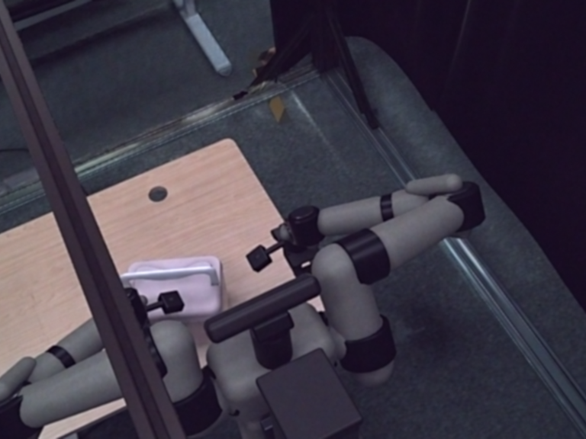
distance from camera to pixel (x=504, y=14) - 8.1 feet
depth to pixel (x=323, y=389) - 3.8 feet
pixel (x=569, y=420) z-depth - 7.8 feet
